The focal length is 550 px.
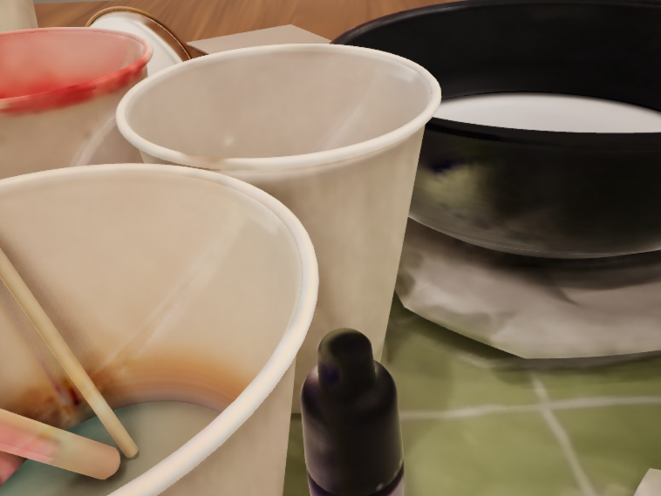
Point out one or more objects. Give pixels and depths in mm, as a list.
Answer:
- thin wooden skewer (29, 300): 102 mm
- pink stained stick (55, 452): 102 mm

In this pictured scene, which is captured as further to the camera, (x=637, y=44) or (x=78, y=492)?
(x=637, y=44)

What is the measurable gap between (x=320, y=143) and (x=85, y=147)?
7.0 centimetres

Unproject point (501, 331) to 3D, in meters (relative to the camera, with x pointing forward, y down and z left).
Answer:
(0.170, 0.026, -0.053)

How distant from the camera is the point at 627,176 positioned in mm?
148

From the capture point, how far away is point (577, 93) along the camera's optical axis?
0.293 meters

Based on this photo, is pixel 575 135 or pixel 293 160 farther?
pixel 575 135

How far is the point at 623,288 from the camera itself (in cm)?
18.3

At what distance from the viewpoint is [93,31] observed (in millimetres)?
195

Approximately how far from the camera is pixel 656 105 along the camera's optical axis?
270mm

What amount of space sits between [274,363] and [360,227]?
0.067 metres

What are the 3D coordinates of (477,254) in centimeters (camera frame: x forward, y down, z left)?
(20.1, 0.3, -5.4)

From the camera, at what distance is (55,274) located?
0.111 metres

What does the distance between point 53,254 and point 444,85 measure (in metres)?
0.240

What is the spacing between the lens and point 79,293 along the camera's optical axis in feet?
0.375

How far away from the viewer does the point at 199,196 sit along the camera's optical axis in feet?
0.336

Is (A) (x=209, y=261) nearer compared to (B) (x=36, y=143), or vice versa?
(A) (x=209, y=261)

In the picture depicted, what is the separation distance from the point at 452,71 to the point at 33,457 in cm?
26.8
